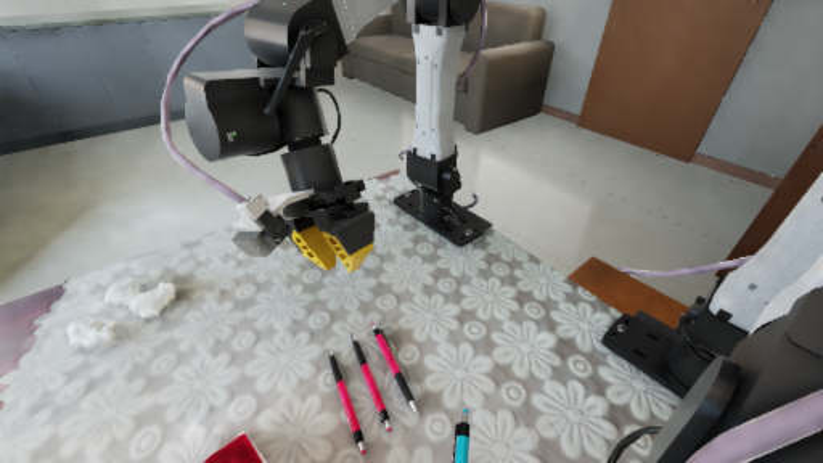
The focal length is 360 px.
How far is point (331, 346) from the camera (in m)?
0.49
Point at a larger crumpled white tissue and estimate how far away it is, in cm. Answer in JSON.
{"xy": [126, 295], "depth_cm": 55.0}
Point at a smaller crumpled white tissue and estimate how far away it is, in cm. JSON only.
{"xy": [82, 336], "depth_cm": 48.8}
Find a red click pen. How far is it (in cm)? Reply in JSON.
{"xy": [386, 348], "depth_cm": 47.8}
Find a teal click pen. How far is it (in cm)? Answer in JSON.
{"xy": [463, 442], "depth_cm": 30.2}
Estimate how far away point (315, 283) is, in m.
0.58
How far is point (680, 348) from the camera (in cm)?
42.4
